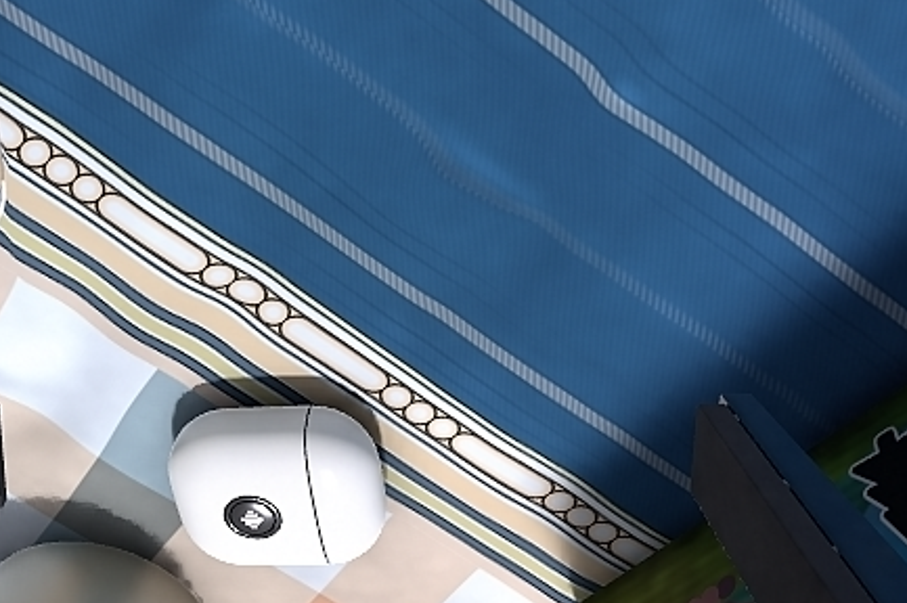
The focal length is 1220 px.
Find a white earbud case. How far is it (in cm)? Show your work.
Pixel: (306, 472)
Endpoints: (171, 485), (383, 485)
Span in pixels = 383 - 171 = 212 px
Physical span ≈ 5.4 cm
Distance = focal length × physical span / span in pixels = 1220 × 5.4 / 212 = 31.1 cm
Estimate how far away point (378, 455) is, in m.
0.312
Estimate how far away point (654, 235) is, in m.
0.278
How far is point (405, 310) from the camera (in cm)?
29.7
